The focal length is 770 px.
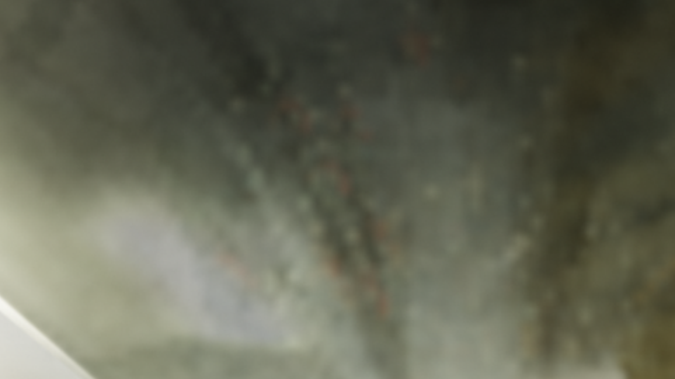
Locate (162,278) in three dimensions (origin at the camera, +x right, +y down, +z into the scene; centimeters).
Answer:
(-1.6, 0.9, 7.8)

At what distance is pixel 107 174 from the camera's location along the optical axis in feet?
0.21

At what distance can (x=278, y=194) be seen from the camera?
0.07 meters

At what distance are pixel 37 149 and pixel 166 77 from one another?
0.01 metres

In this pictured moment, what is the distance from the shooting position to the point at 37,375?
12.6cm

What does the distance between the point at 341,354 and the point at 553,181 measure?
0.125 feet

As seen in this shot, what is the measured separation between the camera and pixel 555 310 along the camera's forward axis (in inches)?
3.52

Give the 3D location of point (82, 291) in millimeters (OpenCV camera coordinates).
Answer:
(-24, 10, 79)

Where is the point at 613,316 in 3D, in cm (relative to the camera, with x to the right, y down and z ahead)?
(3.5, 1.6, 9.2)

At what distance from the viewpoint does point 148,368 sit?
9.3 cm

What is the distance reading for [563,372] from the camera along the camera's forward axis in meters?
0.10

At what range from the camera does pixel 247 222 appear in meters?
0.07

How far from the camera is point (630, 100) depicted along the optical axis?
0.06 metres

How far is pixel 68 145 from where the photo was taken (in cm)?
6.3

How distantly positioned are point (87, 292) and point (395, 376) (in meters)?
0.04
